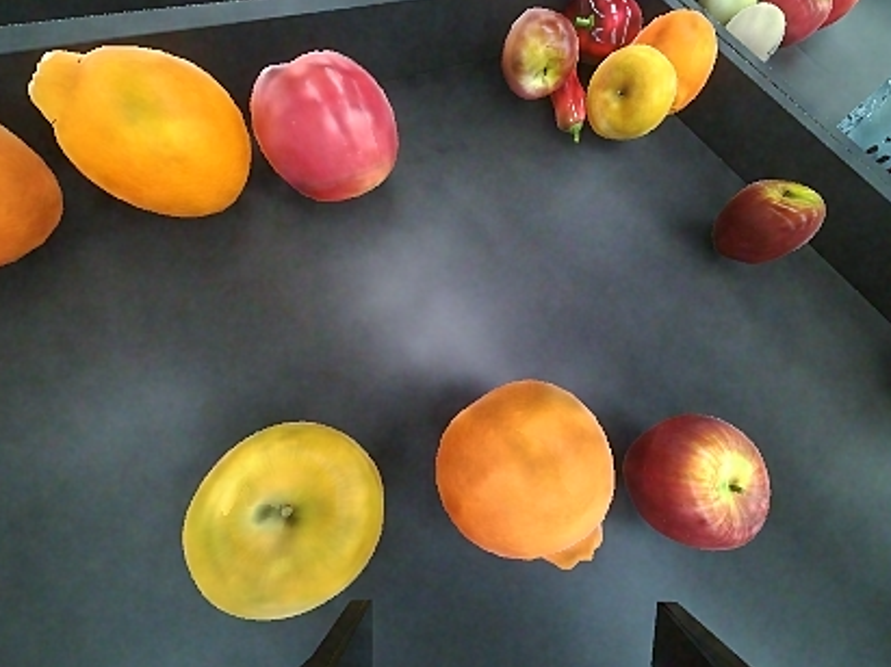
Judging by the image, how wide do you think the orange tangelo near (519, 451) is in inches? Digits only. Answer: 3.5
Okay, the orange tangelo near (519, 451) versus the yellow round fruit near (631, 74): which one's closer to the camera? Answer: orange tangelo
